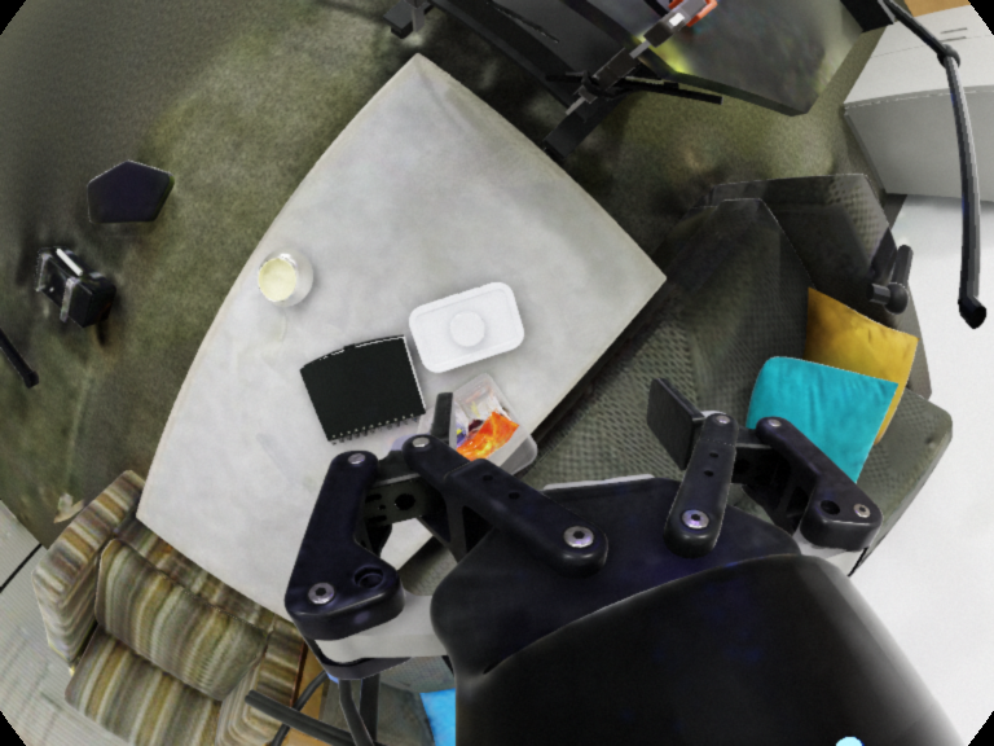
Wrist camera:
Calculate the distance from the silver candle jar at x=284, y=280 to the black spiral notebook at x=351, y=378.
18.4 cm

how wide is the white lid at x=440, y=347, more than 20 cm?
No

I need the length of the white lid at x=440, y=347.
15.8 cm

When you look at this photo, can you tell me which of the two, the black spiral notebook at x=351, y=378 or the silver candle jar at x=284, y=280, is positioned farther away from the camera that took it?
The black spiral notebook

